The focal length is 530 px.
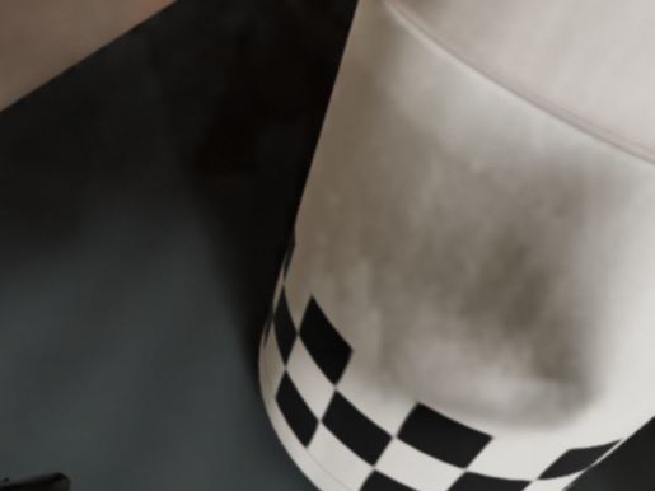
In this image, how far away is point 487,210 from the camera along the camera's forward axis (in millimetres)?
80

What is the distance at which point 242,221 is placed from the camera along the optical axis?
0.771 ft

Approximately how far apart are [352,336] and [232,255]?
0.380 feet

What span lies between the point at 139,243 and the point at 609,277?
0.579ft

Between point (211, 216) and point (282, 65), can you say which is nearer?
point (211, 216)

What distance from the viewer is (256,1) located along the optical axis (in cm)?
45.6

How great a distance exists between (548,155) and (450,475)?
3.10 inches

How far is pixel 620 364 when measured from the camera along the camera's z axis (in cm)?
8.8

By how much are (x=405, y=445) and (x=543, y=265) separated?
5.8cm

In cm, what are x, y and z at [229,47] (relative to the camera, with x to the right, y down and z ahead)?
(-6.7, -13.6, 37.1)

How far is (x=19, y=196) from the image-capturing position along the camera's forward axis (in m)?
0.214

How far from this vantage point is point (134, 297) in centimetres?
19.0

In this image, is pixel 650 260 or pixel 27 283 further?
pixel 27 283

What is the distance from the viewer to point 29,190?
21.8cm

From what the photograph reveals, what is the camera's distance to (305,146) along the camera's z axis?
0.297m

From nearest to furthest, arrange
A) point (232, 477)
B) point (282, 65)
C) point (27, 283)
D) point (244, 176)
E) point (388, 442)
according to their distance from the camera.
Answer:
point (388, 442) → point (232, 477) → point (27, 283) → point (244, 176) → point (282, 65)

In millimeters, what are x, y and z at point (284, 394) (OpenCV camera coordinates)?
(-11, 40, 144)

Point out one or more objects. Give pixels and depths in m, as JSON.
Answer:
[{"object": "white cutlery container", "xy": [412, 340], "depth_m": 0.101}]
